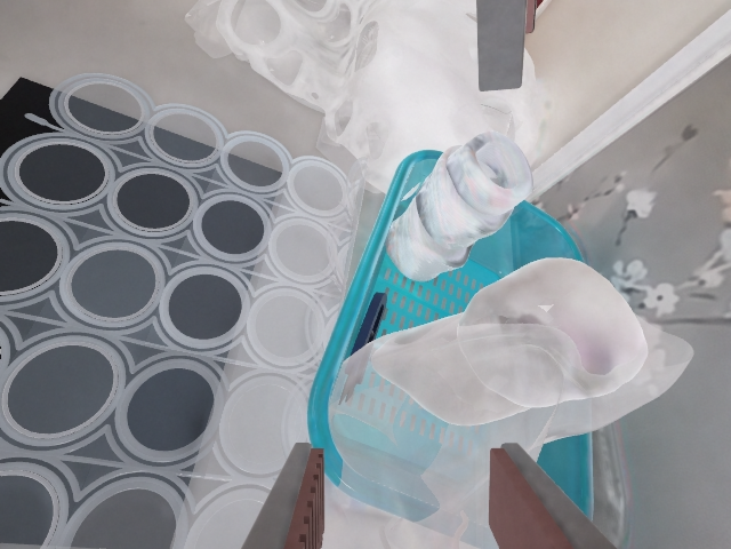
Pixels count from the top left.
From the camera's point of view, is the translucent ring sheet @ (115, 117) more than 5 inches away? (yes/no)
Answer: Yes.
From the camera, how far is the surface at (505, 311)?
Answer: About 8.2 inches.
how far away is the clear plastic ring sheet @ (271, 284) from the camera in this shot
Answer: About 12.3 inches.
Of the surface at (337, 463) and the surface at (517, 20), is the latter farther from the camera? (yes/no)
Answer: No.
